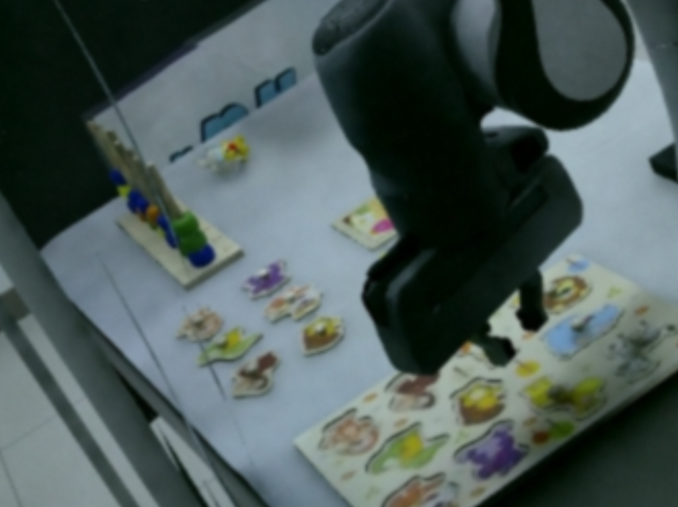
Input: From where this photo was taken, how far away is point (352,81)?
Output: Approximately 104.9 cm
Input: Compute the depth of the wooden animal peg puzzle board at (422,462) in camera coordinates.
Output: Approximately 119.4 cm
Input: Point (409,452) is further than point (619,15) by how much?
Output: Approximately 19.7 cm
Input: Find the depth of point (428,33).
Output: Approximately 106.5 cm
Input: Quick one: depth of point (381,165)?
Output: Approximately 108.7 cm
